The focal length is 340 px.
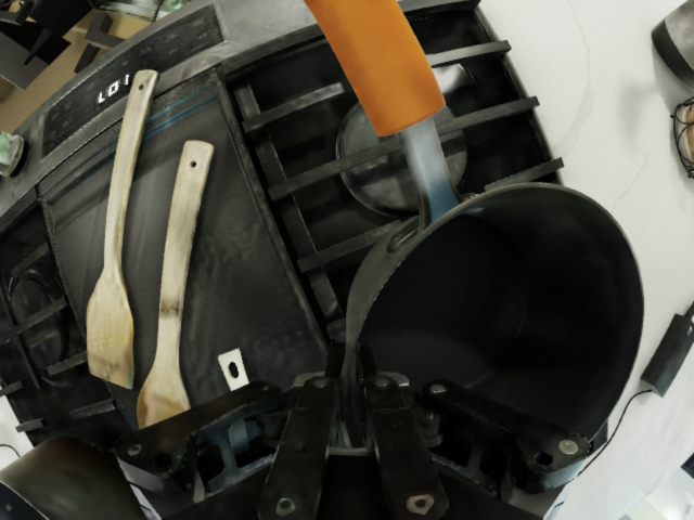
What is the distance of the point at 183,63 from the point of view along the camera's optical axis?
25.8 cm

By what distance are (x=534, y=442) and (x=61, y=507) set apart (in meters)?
0.368

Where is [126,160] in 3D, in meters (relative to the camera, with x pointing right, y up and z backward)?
(-0.191, 0.086, -0.238)

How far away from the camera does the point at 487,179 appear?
305 mm

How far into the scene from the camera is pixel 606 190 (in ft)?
0.946

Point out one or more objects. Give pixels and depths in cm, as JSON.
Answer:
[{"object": "small black box", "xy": [678, 335], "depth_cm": 28.6}, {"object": "black stove grate", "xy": [297, 230], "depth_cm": 27.2}, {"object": "wooden spoon", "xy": [165, 390], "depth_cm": 26.0}, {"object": "wooden spatula", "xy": [101, 330], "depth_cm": 25.2}]

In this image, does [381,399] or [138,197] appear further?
[138,197]

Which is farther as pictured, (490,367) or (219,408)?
(490,367)

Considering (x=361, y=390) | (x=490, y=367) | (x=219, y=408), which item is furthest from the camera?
(x=490, y=367)

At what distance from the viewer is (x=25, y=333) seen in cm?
28.5

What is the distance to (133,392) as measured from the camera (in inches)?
10.52

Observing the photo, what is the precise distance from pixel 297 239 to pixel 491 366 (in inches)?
7.54

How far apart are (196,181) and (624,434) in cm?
62.2

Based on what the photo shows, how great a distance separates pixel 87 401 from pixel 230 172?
0.356 metres

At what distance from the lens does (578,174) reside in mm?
286

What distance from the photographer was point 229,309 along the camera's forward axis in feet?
0.861

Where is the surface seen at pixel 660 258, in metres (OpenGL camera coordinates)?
(0.406, 0.002, -0.300)

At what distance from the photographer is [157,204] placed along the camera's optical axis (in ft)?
0.830
